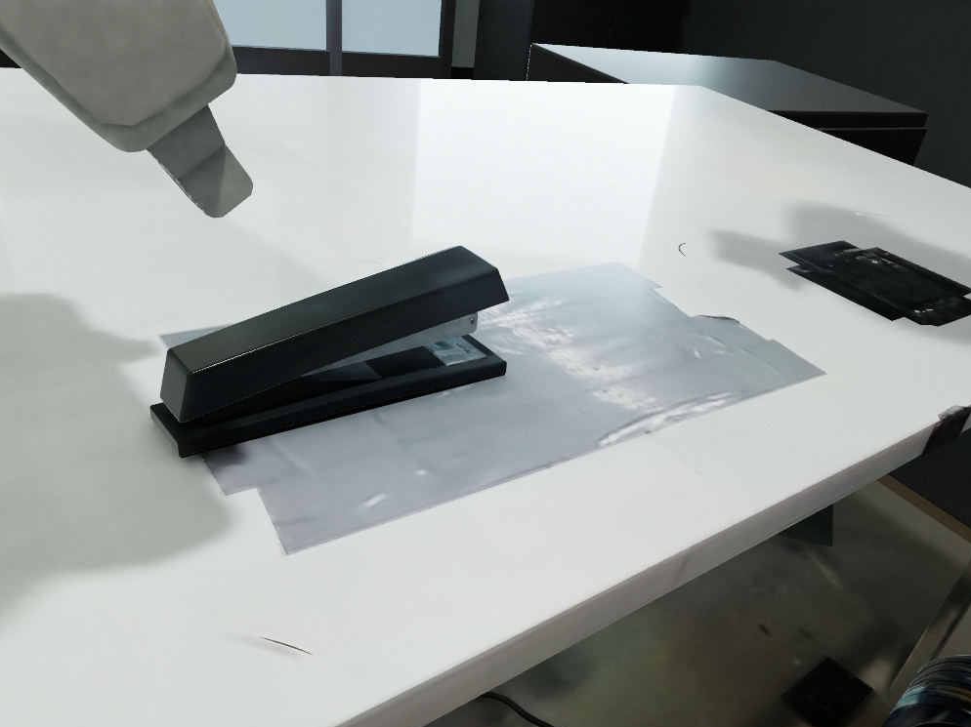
<question>Does a 1.3 in opening suffice to grasp the black stapler across its width? (Y/N)</question>
<answer>N</answer>
<question>How long is the black stapler from one end to the other? Use inches. A rough figure will do.</question>
<answer>approx. 6 in</answer>
<question>How far does the black stapler lie from the point of view of this shot? Use inches. A rough figure will do.</question>
<answer>approx. 15 in</answer>
